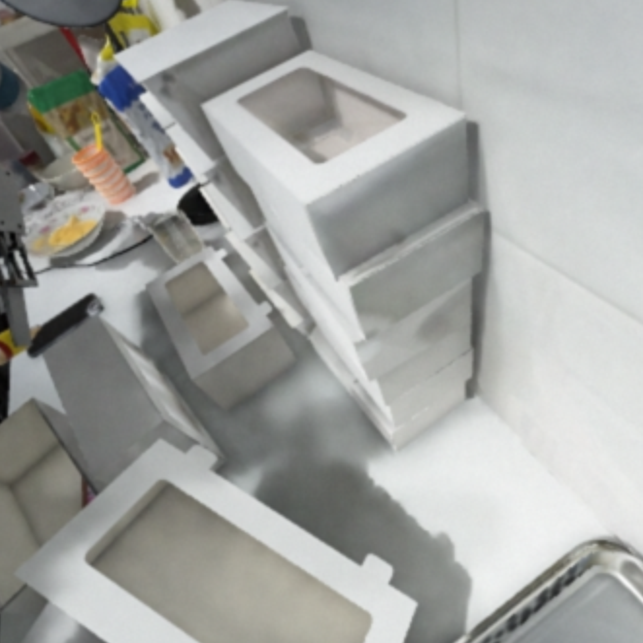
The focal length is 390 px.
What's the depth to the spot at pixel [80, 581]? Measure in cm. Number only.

26.7

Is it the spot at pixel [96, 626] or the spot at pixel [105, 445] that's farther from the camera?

spot at pixel [105, 445]

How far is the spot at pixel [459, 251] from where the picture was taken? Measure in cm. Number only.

26.6

